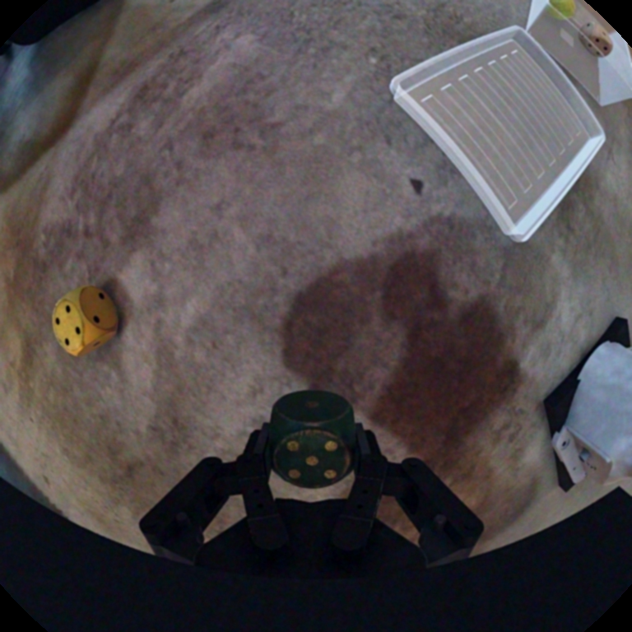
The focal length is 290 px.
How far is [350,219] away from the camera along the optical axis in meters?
0.216

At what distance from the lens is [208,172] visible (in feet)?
0.685

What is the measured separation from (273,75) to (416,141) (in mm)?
144

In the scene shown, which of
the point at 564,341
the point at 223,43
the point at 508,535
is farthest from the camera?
the point at 508,535

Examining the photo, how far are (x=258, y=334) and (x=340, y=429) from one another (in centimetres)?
11.3

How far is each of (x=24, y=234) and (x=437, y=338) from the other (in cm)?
48.5

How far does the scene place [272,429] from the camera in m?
0.151

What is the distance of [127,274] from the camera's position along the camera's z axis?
0.222m

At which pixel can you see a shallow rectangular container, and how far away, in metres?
[548,127], 0.192 metres

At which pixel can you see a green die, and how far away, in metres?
(300, 457), 0.147 metres

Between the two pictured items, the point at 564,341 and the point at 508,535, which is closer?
the point at 564,341

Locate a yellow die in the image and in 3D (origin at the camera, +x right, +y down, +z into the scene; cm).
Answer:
[83,313], at (-19.1, -0.2, 18.0)

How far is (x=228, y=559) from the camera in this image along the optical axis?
0.227ft

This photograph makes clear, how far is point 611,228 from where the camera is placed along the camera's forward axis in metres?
0.212

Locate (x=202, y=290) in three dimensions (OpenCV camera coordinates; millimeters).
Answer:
(-94, -21, 225)

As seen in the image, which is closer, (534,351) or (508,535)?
(534,351)

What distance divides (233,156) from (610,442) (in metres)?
0.455

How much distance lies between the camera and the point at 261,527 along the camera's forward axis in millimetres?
79

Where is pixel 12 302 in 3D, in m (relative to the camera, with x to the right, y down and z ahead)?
(-0.403, -0.018, 0.224)

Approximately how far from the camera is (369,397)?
0.240 metres
